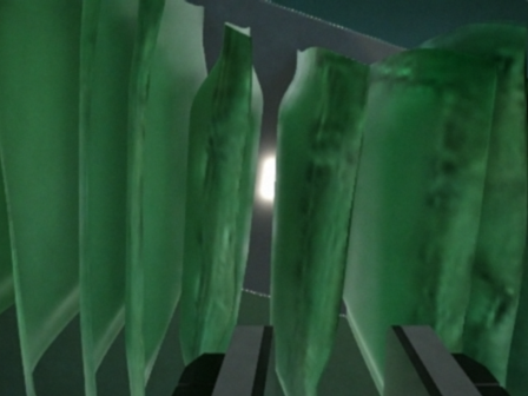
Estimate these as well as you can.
**Does the green packet at <315, 196> lie closer than 5.7 centimetres to the tips of the claw? Return a boolean.**
true

**Does the spot at <387, 109> lie closer than 10 centimetres to the tips of the claw? Return a boolean.**
true

**Does the spot at <13, 130> lie closer than 10 centimetres to the tips of the claw? Return a boolean.**
true

